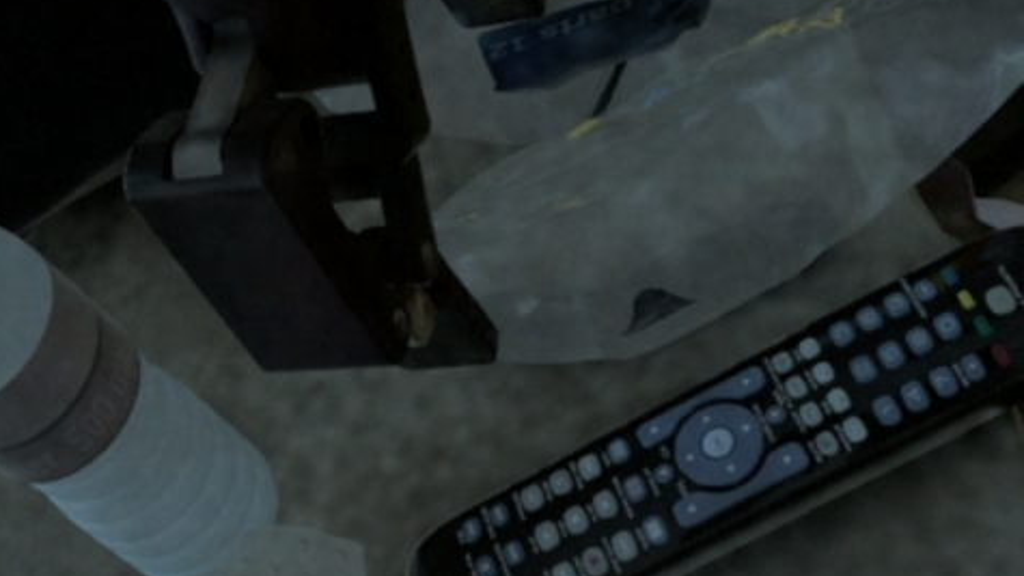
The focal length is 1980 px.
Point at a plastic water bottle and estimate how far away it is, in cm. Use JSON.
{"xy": [123, 441], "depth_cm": 57.3}
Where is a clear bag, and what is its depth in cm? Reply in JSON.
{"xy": [695, 229], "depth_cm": 58.9}
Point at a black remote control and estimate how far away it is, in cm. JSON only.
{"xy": [509, 572], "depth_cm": 56.3}
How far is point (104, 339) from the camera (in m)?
0.561
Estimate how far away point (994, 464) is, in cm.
54.2
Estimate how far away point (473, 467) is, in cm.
61.9
